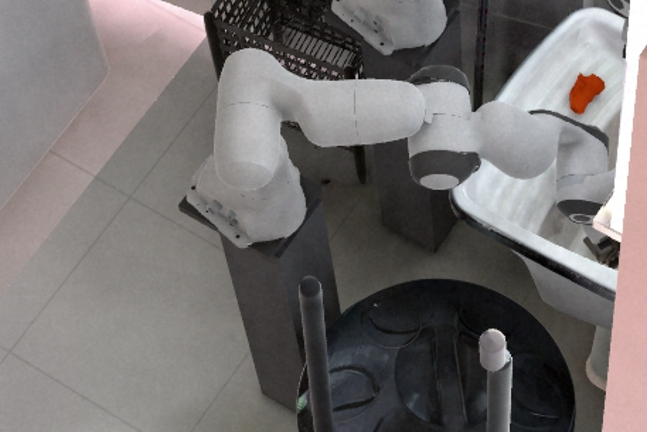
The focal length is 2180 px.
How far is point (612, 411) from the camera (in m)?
3.00
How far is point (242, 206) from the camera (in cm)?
389.3
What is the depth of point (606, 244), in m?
4.08
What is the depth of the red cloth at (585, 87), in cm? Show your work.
True size ≈ 7.4 cm
Opposite edges: (570, 104), (595, 76)
Size in pixels = √((595 − 570)² + (104 − 76)²) = 38 px
Depth = focal length × true size / size in pixels = 2180 × 7.4 / 38 = 424.5 cm
